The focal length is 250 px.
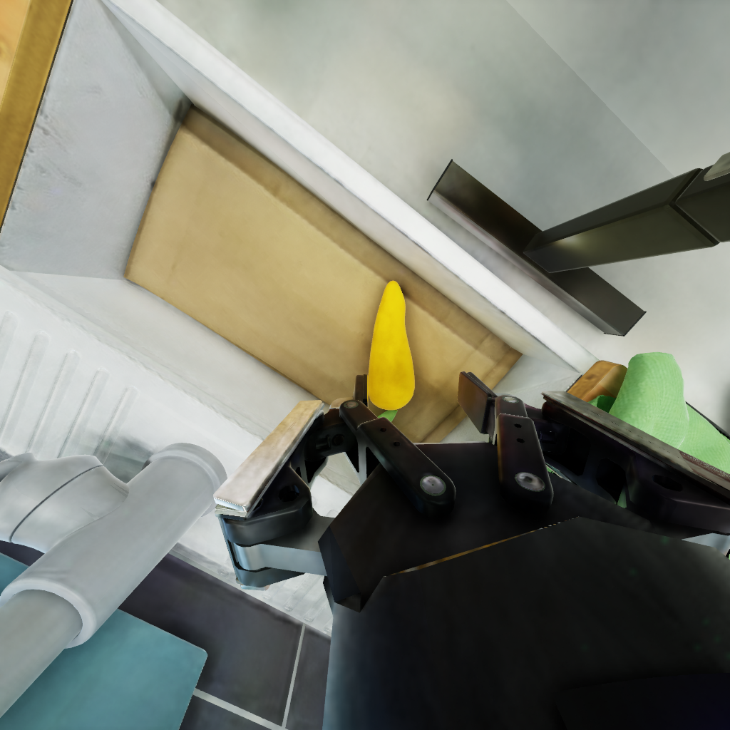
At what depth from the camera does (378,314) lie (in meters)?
0.20

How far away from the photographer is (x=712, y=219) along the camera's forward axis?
0.29 m

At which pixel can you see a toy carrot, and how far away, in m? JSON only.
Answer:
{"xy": [389, 331], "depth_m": 0.198}

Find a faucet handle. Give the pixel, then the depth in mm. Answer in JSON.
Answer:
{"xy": [30, 477], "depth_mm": 106}

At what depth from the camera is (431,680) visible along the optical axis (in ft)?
0.09

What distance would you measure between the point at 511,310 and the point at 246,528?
0.16m

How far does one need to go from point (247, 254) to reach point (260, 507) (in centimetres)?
20.7

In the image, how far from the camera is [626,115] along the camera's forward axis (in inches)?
22.97

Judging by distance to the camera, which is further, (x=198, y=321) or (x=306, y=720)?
(x=198, y=321)

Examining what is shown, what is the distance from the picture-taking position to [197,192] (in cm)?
20.0

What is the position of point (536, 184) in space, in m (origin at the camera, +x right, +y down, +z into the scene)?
(0.418, -0.439, 0.619)

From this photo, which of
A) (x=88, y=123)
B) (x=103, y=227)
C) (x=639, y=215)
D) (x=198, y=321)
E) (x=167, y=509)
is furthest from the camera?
(x=639, y=215)

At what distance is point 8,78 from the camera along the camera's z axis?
0.12 m

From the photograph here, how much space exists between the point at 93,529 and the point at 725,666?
172 millimetres

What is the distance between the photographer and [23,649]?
7.8 centimetres

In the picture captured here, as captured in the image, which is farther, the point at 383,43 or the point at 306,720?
the point at 383,43

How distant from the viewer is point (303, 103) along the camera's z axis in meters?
0.59

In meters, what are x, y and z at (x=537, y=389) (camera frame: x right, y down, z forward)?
(0.121, 0.017, 0.178)

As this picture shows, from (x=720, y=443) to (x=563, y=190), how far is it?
722mm
